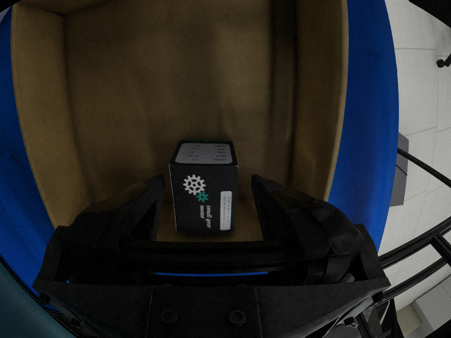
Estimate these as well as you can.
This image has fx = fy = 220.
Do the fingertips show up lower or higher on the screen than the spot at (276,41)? Lower
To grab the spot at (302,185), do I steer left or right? right
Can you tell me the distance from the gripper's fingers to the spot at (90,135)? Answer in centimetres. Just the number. 12.6
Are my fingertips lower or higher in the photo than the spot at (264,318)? Higher
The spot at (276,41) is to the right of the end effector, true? Yes
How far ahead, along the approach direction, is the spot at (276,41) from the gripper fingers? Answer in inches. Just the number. 2.3
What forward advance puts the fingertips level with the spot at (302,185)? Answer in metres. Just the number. 0.009
